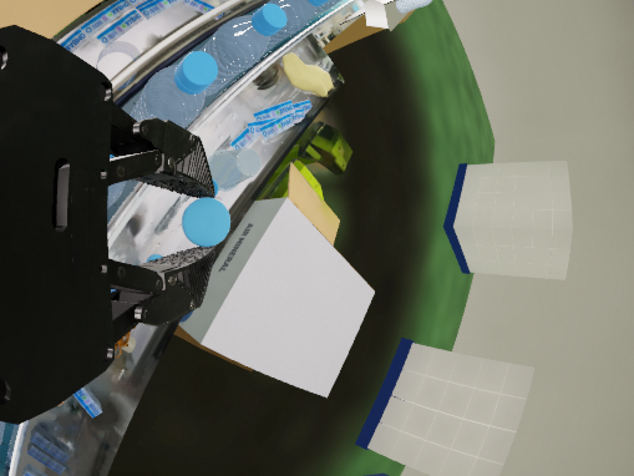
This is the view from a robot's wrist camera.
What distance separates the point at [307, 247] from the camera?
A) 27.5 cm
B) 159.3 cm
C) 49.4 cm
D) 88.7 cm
C) 49.4 cm
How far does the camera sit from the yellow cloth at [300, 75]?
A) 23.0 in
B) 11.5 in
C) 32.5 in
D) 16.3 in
A) 23.0 in
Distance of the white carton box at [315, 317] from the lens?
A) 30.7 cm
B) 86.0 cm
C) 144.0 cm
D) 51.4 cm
D) 51.4 cm
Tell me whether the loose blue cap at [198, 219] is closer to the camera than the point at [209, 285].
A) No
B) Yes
B) Yes
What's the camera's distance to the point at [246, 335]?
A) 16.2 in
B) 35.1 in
A) 16.2 in
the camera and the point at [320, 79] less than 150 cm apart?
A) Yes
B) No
A) Yes
